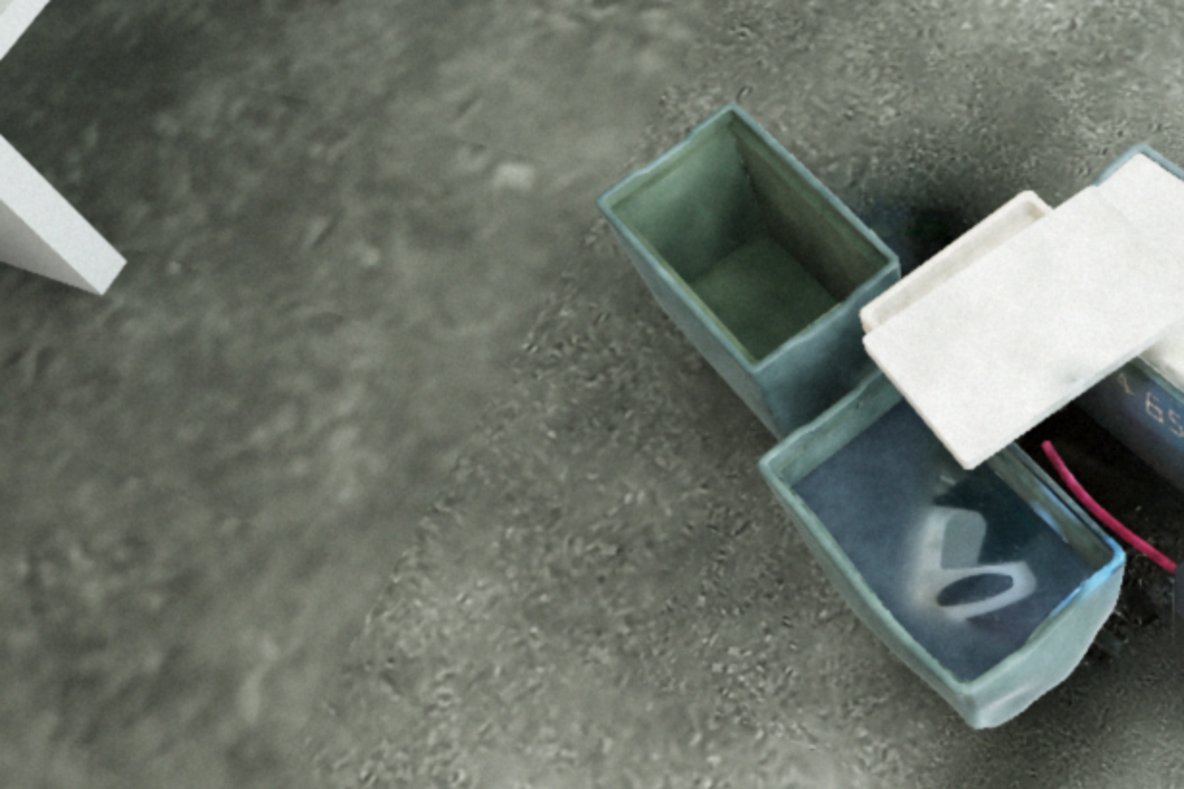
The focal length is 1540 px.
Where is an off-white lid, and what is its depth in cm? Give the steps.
Position in the image: (965, 341)
Endpoints: (912, 406), (1153, 241)
Span in pixels = sqrt((1153 - 912)^2 + (406 - 241)^2) = 292 px
Real span: about 56.5 cm
Distance from the camera = focal length * real span / span in pixels = 1540 * 56.5 / 292 = 298.0 cm
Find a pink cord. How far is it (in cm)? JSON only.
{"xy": [1171, 568], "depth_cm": 311.3}
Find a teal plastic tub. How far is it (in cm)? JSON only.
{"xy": [1002, 689], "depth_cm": 268.6}
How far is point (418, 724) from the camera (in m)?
3.324
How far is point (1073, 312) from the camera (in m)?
2.888
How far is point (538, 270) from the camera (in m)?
3.920
